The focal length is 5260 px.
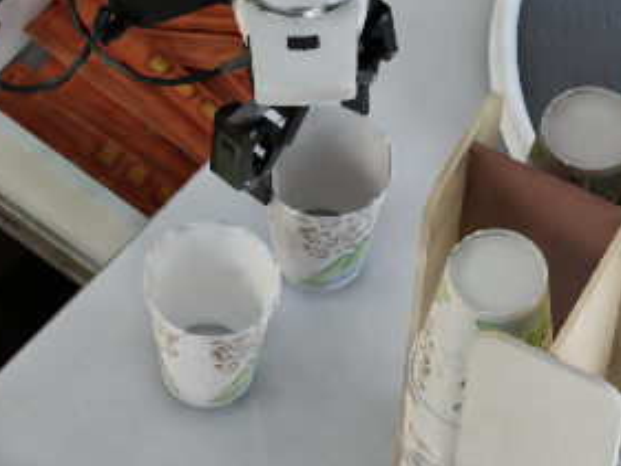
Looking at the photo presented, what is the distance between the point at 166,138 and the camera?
3712mm

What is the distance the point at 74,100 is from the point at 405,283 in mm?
346

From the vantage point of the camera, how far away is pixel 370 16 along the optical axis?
11.062ft

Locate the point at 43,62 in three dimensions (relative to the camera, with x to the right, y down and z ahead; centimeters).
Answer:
(-19.3, -12.3, 379.0)

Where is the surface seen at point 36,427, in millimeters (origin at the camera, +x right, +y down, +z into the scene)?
(-180, 128, 3443)

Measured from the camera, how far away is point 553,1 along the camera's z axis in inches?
141.91

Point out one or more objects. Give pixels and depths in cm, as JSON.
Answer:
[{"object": "pack", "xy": [58, 124], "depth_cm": 371.9}, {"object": "paper cup", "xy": [206, 297], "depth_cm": 345.7}]

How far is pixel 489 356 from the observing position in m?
2.973

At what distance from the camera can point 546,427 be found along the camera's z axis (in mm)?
3005

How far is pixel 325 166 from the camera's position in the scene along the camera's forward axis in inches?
137.54

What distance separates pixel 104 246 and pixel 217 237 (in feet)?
0.852

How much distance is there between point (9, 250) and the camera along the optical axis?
4520mm

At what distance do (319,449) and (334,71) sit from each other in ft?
1.051

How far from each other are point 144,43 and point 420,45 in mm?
239

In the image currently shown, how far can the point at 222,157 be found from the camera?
335.1 cm
